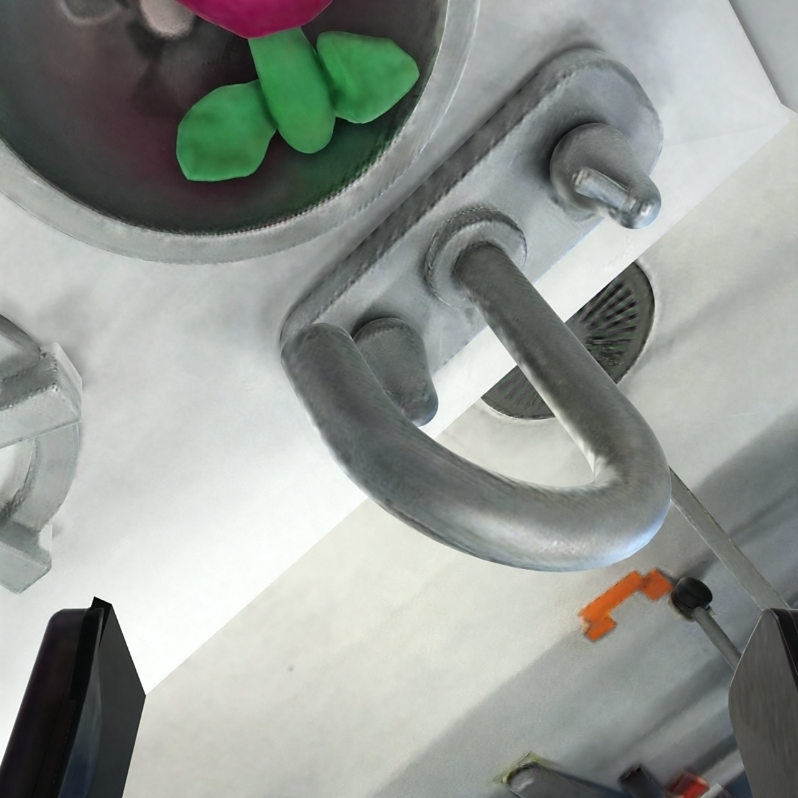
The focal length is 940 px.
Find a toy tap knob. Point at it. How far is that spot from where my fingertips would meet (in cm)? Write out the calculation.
Where the fingertips would meet: pixel (432, 588), depth ≈ 12.7 cm
Toy tap knob: pixel (613, 168), depth ≈ 29.5 cm
Forward = object depth - fingertip depth = 29.5 - 12.7 = 16.8 cm
Right of the fingertips ≈ 6.3 cm
Down from the fingertips ≈ -9.9 cm
Straight-line distance = sqrt(forward^2 + right^2 + down^2) = sqrt(16.8^2 + 6.3^2 + (-9.9)^2) = 20.5 cm
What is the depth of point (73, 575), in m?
0.378
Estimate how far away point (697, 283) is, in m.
1.038
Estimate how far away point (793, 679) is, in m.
0.104
